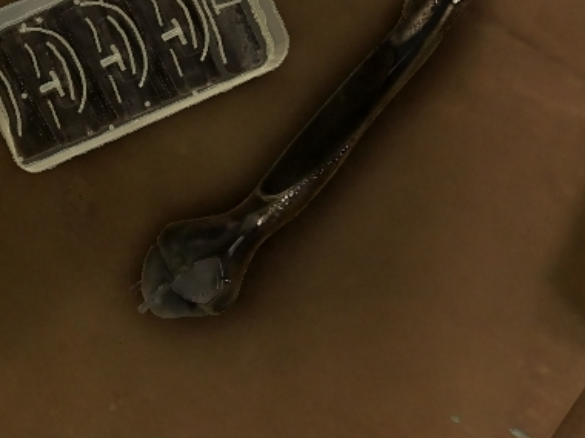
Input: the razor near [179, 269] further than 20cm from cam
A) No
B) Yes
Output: B) Yes
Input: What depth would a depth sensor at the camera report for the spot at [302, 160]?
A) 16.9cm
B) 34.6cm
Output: B) 34.6cm
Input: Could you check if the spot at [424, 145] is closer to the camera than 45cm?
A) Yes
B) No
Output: A) Yes
